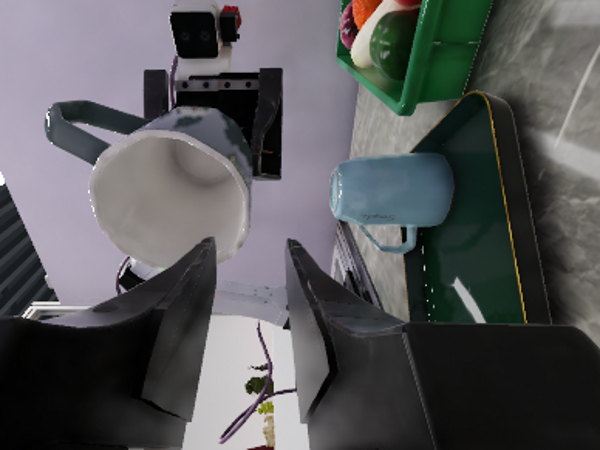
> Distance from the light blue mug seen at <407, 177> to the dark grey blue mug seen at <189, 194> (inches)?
My estimate is 9 inches.
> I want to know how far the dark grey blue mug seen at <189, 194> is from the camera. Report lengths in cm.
Its depth is about 25 centimetres.
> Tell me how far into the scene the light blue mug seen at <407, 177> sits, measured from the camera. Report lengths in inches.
It's 14 inches away.
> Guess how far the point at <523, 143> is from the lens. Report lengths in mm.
Estimated at 270 millimetres.
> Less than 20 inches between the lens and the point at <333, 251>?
No.
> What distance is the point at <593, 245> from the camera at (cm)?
It's 22 centimetres away.
